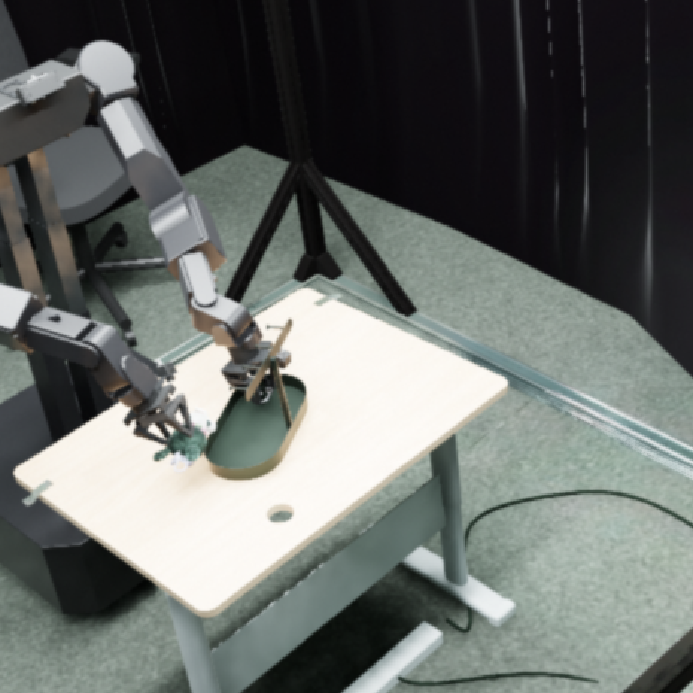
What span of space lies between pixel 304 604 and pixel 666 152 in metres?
1.494

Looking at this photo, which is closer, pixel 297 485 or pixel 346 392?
pixel 297 485

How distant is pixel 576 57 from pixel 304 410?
4.920 feet

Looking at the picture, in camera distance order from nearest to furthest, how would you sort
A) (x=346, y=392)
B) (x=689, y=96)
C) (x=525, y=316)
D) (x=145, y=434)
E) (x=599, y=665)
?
1. (x=145, y=434)
2. (x=346, y=392)
3. (x=599, y=665)
4. (x=689, y=96)
5. (x=525, y=316)

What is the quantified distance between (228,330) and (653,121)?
1367mm

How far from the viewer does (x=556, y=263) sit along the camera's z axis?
4114mm

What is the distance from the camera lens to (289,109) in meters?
3.932

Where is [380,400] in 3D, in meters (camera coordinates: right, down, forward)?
(0.067, 0.105, 2.754)

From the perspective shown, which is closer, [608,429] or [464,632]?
[464,632]

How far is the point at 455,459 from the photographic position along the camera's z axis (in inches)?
115.74

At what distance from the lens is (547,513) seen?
3.359 meters

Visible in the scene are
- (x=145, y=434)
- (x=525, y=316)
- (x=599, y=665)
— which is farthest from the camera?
(x=525, y=316)

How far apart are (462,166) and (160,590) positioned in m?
1.686

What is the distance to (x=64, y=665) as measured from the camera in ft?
10.349

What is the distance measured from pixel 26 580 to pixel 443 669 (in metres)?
1.017

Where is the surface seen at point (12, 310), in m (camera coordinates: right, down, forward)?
(-0.592, -0.063, 2.478)

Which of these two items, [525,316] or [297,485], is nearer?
[297,485]

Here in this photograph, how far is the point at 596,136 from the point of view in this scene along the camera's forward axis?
3734mm

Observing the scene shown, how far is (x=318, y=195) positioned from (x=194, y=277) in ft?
4.533

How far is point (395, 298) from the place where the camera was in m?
3.999

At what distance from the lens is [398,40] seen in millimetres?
4272

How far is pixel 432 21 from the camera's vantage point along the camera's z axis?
13.424ft

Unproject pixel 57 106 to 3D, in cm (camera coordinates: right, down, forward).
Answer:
(-58.4, -48.5, 282.1)
